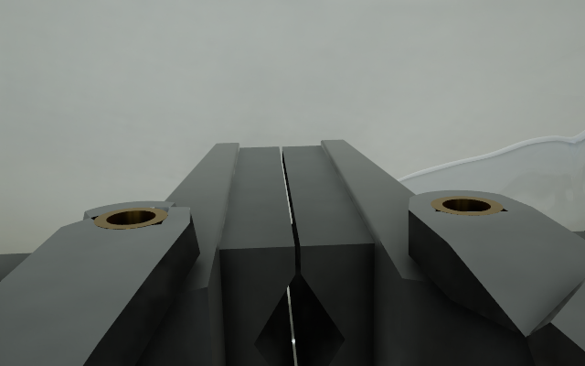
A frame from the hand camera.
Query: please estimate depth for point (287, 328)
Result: About 3.1 inches.
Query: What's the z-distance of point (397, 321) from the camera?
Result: About 2.0 inches.
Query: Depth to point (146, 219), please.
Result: About 2.0 inches.
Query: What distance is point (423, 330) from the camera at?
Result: About 1.9 inches.
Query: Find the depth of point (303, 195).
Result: About 3.1 inches.
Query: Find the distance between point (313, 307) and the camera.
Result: About 3.0 inches.
